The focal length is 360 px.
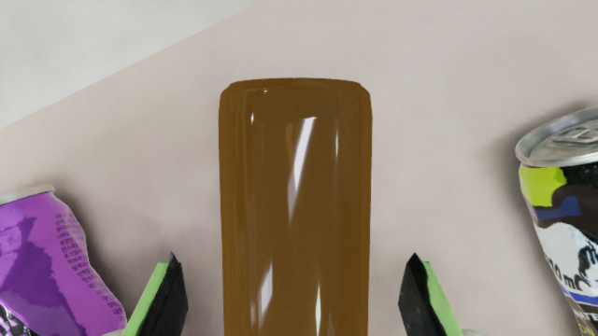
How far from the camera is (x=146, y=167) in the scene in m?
0.157

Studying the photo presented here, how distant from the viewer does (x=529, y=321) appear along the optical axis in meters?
0.166

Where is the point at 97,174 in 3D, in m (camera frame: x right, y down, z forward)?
(-0.088, 0.003, 0.157)

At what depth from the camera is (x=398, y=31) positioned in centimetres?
15.0

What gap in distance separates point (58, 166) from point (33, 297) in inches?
2.34

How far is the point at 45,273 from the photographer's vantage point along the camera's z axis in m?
0.126

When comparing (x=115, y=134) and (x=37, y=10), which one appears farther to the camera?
(x=37, y=10)

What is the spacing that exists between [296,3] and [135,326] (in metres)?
0.130

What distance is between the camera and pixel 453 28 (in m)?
0.150

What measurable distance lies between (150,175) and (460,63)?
141mm

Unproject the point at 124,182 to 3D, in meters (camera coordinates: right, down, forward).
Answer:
(-0.077, 0.006, 0.158)

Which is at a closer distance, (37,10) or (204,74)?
(204,74)

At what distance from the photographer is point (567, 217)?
129mm

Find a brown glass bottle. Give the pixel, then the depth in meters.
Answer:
(306, 211), 0.104 meters

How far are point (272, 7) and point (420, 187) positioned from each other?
10.0 centimetres

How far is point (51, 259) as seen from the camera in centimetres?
12.9

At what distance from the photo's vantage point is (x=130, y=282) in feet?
0.536

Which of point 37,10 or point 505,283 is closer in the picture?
point 505,283
